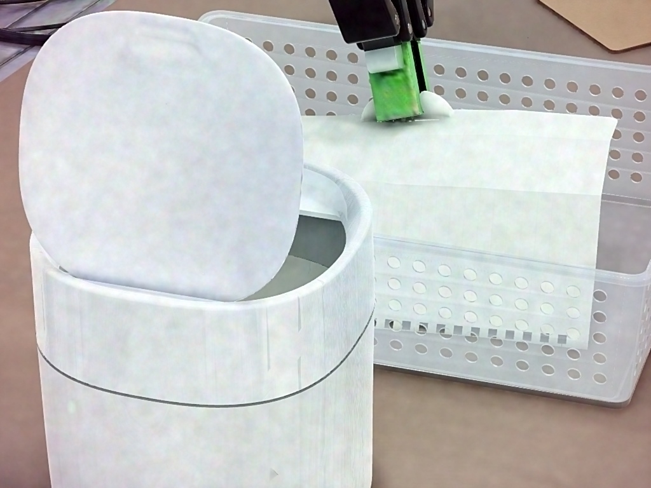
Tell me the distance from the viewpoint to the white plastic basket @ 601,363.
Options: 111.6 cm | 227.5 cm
111.6 cm
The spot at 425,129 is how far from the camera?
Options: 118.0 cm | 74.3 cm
118.0 cm
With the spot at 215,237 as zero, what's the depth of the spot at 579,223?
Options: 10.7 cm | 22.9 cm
22.9 cm
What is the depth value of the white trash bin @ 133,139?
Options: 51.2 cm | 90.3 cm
90.3 cm
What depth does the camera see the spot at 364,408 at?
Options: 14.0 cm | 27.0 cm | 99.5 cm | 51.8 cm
99.5 cm
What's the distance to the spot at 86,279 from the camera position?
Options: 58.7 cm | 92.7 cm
92.7 cm
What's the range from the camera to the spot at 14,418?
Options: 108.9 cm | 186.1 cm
108.9 cm
